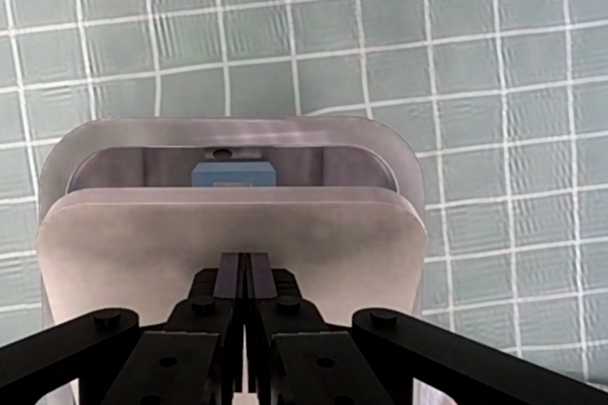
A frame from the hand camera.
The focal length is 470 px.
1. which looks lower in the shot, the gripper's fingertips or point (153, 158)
the gripper's fingertips
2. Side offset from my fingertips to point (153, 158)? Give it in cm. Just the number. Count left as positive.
6
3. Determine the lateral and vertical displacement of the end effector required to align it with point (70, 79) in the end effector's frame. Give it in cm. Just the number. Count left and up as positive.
[12, 7]
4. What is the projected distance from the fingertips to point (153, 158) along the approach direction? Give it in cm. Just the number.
20
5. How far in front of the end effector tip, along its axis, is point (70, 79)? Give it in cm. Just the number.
20
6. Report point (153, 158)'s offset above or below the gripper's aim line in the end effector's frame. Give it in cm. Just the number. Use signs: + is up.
2
